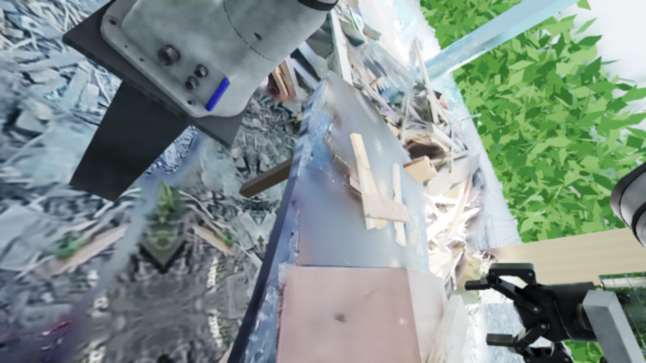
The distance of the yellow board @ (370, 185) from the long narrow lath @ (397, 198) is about 16.7 cm.
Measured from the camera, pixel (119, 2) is 37.0 cm away.
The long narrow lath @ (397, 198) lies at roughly 88.0 cm from the camera.
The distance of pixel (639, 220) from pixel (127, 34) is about 69.5 cm.
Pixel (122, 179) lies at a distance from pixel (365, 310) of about 66.8 cm.
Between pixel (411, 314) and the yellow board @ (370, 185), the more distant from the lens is the yellow board @ (370, 185).
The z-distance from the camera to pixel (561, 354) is 37.4 cm.
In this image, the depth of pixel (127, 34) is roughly 35.9 cm.
